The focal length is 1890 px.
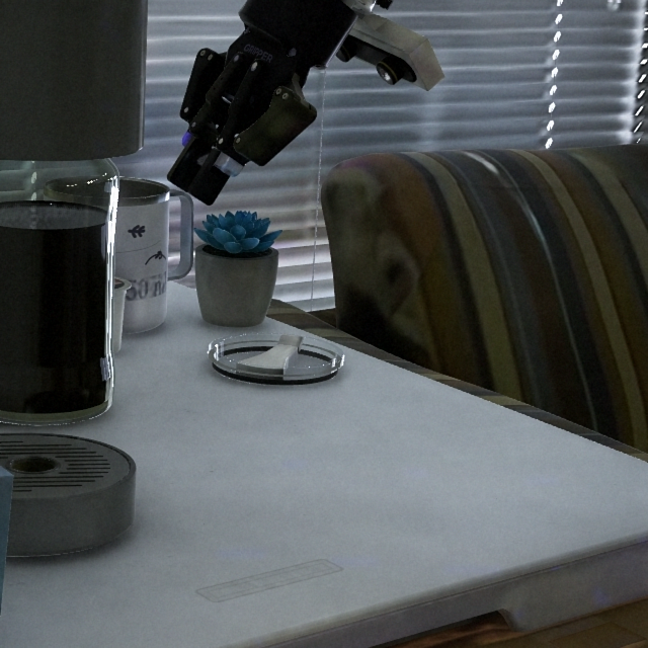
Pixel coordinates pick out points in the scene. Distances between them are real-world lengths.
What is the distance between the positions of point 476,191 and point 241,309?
32.6cm

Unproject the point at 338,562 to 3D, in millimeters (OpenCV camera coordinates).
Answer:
(7, 118, 936)

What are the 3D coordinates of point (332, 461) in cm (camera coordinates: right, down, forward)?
(0.5, 7.9, 108.5)

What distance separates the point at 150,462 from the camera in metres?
1.068

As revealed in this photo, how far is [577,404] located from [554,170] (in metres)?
0.225

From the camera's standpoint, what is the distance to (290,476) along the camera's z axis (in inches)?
41.58

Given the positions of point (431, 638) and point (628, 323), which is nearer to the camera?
point (431, 638)

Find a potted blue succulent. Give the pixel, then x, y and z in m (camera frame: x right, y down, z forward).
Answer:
(240,261), at (-0.059, -0.044, 1.339)

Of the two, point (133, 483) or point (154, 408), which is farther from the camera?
point (154, 408)

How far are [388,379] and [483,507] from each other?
0.243 m

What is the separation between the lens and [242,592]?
893 millimetres

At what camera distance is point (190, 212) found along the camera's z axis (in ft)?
4.529

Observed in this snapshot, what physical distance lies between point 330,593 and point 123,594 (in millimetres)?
98

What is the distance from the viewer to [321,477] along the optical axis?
105.7cm

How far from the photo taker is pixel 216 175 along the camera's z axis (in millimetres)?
1354

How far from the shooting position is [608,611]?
3.252 ft

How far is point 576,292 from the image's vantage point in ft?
5.346
